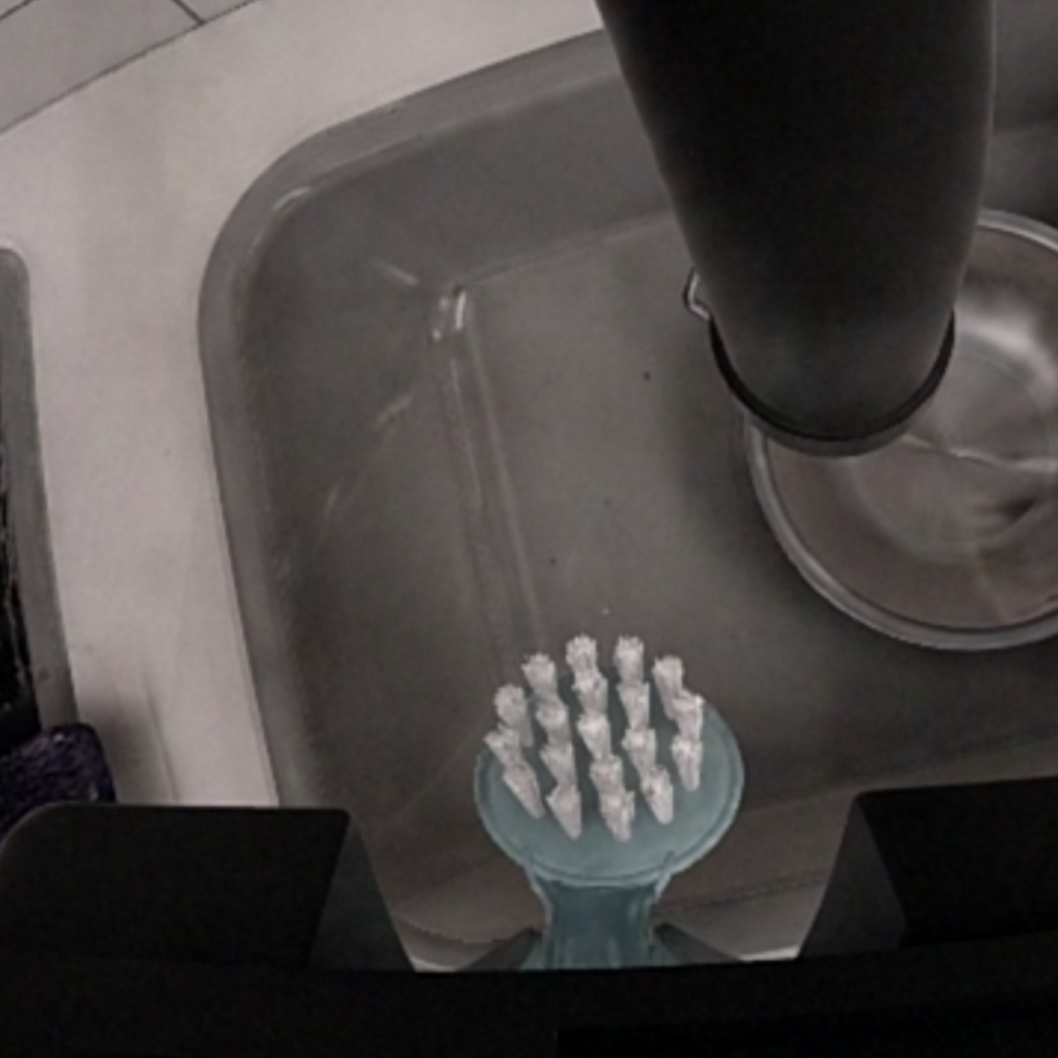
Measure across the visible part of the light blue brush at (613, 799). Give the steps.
True span ≈ 3.9 cm
Edges: (501, 848), (737, 745)
Span in pixels = √((737 - 501)² + (848 - 745)²) = 257 px
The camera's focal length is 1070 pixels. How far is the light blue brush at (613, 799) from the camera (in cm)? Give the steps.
Distance from the camera = focal length × true span / span in pixels = 1070 × 3.9 / 257 = 16.2 cm
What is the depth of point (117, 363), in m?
0.226
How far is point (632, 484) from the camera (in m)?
0.263
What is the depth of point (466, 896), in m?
0.215
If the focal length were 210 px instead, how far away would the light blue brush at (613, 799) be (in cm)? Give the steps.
Distance from the camera = focal length × true span / span in pixels = 210 × 3.9 / 257 = 3.2 cm
